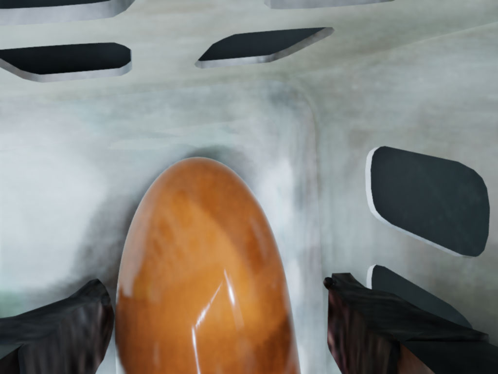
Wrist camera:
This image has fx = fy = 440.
Do I correct left or right to get aligned with the spot at 37,239?
=> My answer: left.
Do I correct left or right to get aligned with the spot at 123,212?
=> My answer: left.
Do I correct left or right to get aligned with the spot at 291,163?
=> My answer: right.
Is the spot at 291,163 higher or lower than the gripper's aim point in the wrist camera, and by what distance?
=> Just 1.8 cm up.
how far do I still have to push forward to be even with the spot at 291,163
=> Approximately 2.5 cm.
Estimate how far from the lens the spot at 123,212 is.
=> 9.5 cm.
What advance is still needed to bring the fingertips level with the spot at 37,239?
=> About 0.6 cm.
